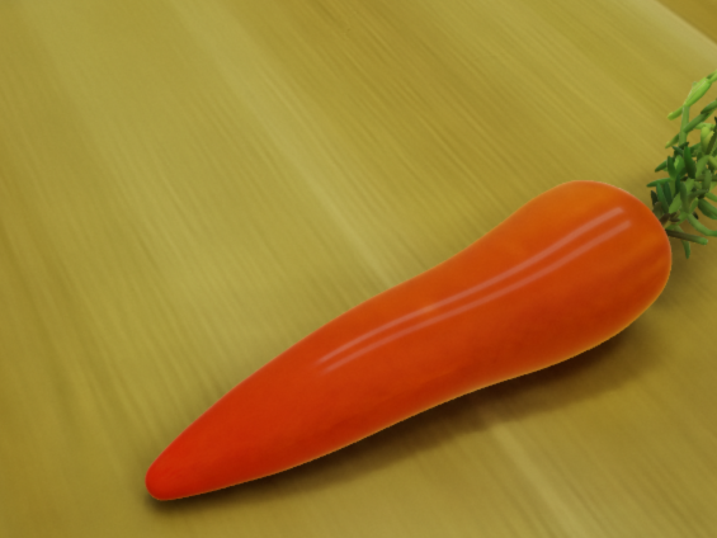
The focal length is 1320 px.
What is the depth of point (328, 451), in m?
0.33
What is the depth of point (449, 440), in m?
0.34
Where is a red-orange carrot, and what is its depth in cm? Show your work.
Location: (500, 322)
Edges: (453, 255), (532, 371)
Apparent size = √((532 − 453)² + (371 − 255)²) = 140 px
True size ≈ 3.6 cm
Depth = focal length × true size ÷ apparent size = 1320 × 3.6 ÷ 140 = 33.9 cm
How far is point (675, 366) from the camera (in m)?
0.36
